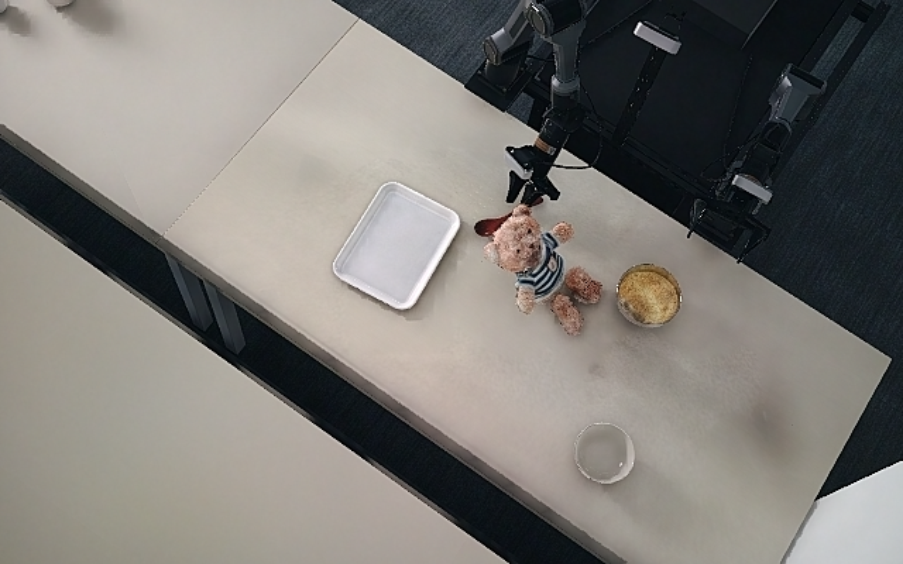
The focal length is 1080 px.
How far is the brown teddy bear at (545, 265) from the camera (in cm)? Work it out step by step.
True size ≈ 21.0 cm
Edges: (519, 311), (569, 225)
Size in pixels = √((569 − 519)² + (311 − 225)²) = 99 px
Depth = focal length × true size / size in pixels = 1080 × 21.0 / 99 = 229.1 cm
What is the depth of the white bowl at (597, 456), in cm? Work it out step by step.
True size ≈ 12.0 cm
Edges: (604, 423), (604, 483)
Size in pixels = 483 − 423 = 60 px
Depth = focal length × true size / size in pixels = 1080 × 12.0 / 60 = 216.0 cm
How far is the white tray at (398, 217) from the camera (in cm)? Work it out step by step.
True size ≈ 19.5 cm
Edges: (358, 222), (435, 268)
Size in pixels = √((435 − 358)² + (268 − 222)²) = 90 px
Depth = focal length × true size / size in pixels = 1080 × 19.5 / 90 = 234.0 cm
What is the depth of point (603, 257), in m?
2.356
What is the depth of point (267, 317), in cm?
224.1
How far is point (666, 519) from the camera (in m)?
2.153
